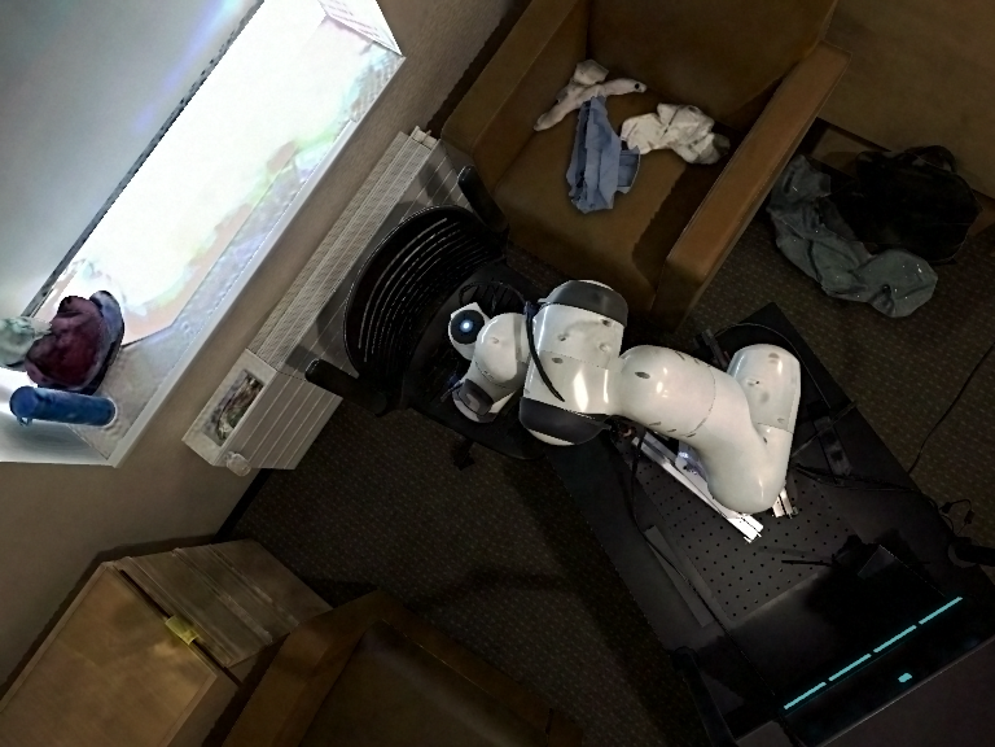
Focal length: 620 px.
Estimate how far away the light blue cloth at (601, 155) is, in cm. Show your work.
Actual size ≈ 19.6 cm
Edge pixels: (572, 150), (639, 163)
Size in pixels = √((639 - 572)² + (163 - 150)²) = 68 px
Distance from the camera = focal length × actual size / size in pixels = 620 × 19.6 / 68 = 178.7 cm
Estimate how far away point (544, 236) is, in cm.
185.1
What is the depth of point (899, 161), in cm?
172.4
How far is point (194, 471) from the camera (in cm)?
182.0
